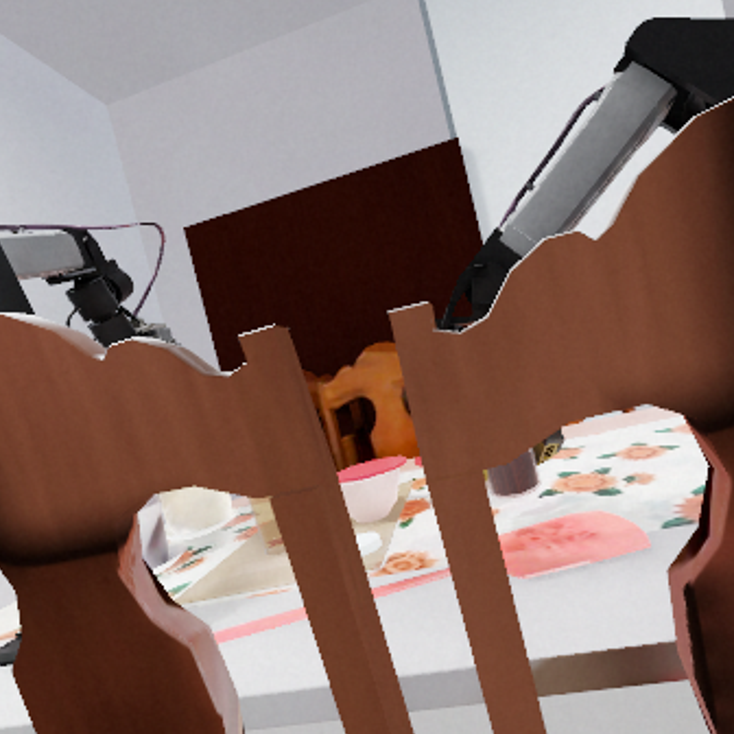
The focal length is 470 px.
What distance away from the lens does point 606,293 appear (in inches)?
9.35

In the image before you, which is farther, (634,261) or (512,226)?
(512,226)

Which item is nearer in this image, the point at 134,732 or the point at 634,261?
the point at 634,261

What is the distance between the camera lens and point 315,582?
28.3 centimetres

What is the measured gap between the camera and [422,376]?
0.867 feet

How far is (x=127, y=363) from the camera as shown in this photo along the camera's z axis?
0.303 metres

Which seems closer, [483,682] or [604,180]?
[483,682]

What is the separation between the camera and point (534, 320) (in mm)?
247

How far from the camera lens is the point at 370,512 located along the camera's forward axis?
712 mm

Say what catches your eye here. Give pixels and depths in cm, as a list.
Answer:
- tan placemat (243, 569): 66.6 cm
- dining chair (33, 459): 32.8 cm

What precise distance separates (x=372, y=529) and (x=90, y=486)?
1.471ft

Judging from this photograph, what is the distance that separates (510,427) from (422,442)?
0.051 metres

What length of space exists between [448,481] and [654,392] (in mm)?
120

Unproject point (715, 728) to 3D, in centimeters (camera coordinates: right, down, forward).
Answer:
(21.2, 22.0, 25.3)

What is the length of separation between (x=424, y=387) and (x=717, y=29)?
0.380 meters

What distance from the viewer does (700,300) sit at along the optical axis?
228 mm

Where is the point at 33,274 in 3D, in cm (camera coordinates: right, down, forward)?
(-41.0, -11.1, 63.1)

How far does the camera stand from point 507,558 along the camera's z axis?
464 mm
